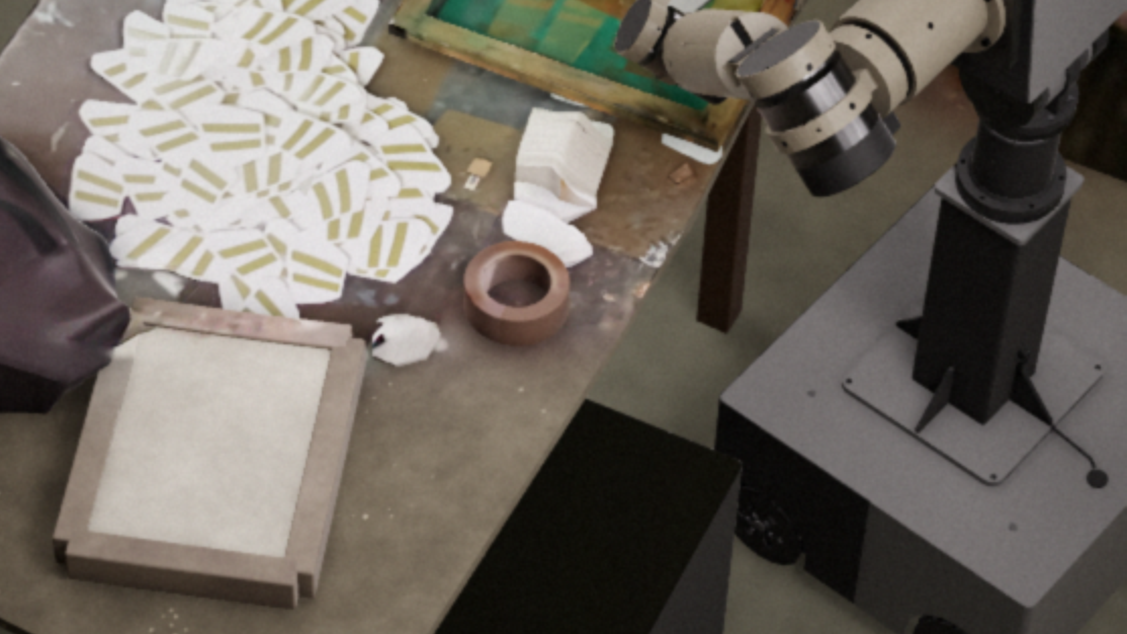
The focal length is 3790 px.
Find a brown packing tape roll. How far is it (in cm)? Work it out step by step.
Location: (551, 317)
Edge pixels: (463, 293), (568, 293)
Span in the image = 568 − 463 = 105 px
Actual span ≈ 12.0 cm
Distance = focal length × actual span / span in the image = 3790 × 12.0 / 105 = 433.1 cm
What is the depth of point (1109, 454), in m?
4.927
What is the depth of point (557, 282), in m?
4.342
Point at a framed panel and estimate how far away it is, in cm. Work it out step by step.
Location: (166, 446)
Edge pixels: (83, 424), (339, 479)
Span in the image = √((339 − 83)² + (479 − 424)²) = 262 px
Actual span ≈ 29.6 cm
Distance = focal length × actual span / span in the image = 3790 × 29.6 / 262 = 428.2 cm
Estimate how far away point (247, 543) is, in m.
4.120
